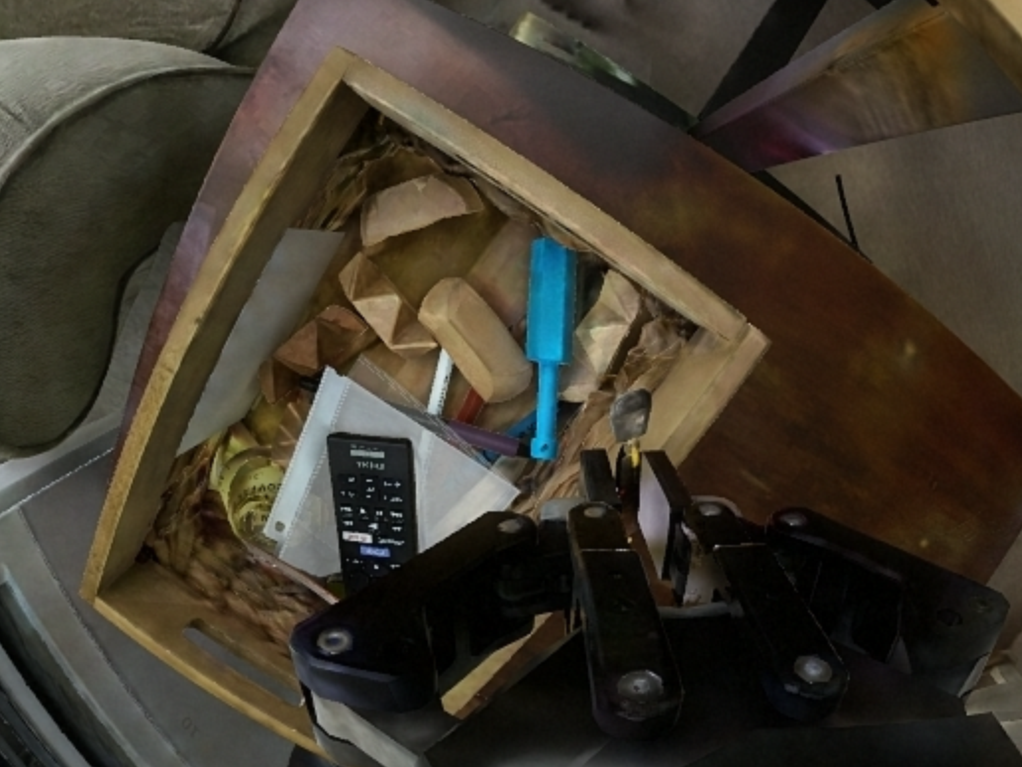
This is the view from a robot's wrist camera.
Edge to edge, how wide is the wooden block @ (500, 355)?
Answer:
0.033 m
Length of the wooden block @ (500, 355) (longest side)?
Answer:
0.070 m
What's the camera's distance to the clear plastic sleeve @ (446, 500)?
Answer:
0.299 m
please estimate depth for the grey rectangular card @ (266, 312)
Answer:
0.268 m
